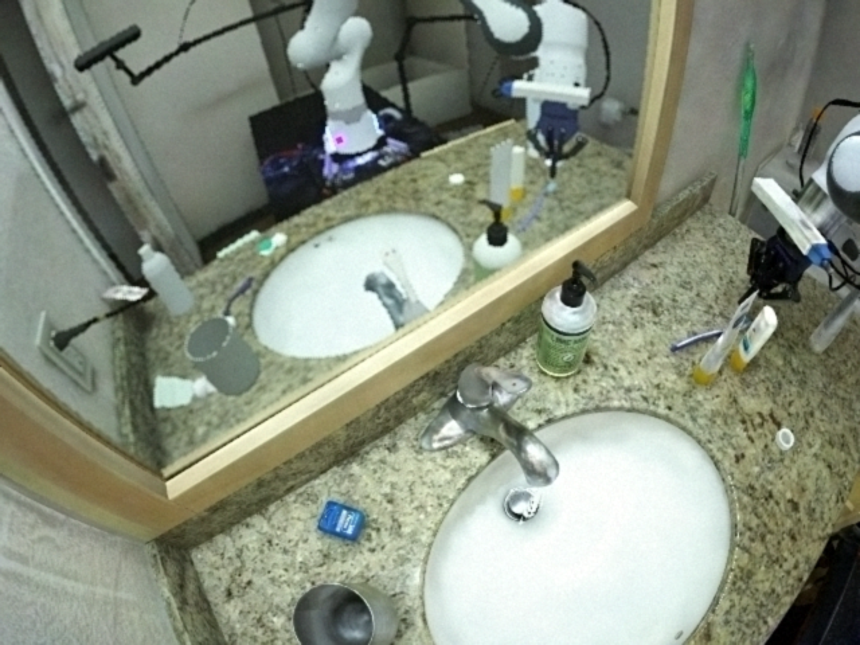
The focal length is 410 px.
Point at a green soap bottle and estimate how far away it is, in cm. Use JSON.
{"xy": [566, 337], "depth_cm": 46.5}
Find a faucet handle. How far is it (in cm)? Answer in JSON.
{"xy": [479, 391], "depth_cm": 44.1}
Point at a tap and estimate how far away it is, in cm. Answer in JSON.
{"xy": [450, 417], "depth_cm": 50.0}
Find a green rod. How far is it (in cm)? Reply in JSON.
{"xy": [750, 71], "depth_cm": 50.4}
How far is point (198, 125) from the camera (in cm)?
19.3
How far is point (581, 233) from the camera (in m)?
0.51
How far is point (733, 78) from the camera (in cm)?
52.1
